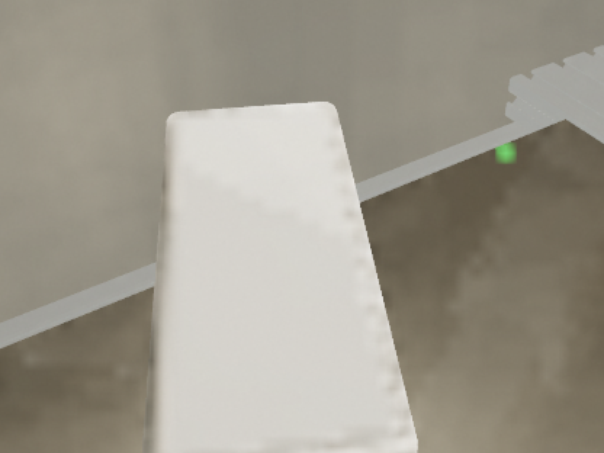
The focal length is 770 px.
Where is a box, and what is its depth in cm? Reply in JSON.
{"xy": [230, 415], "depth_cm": 14.3}
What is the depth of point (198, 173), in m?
0.20
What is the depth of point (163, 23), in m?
0.34
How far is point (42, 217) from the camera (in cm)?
35.8
